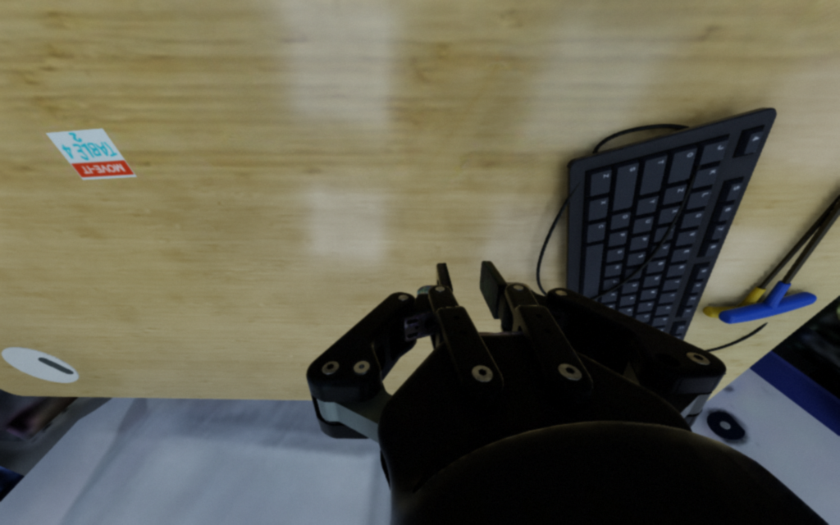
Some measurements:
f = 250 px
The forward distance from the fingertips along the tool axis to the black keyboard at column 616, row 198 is 59mm.
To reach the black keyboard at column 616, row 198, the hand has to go right.
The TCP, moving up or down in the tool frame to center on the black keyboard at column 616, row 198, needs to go 42mm up.
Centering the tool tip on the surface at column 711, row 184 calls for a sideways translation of 207mm to the right.
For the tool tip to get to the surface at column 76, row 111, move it 301mm to the left, 108mm up and 77mm forward.
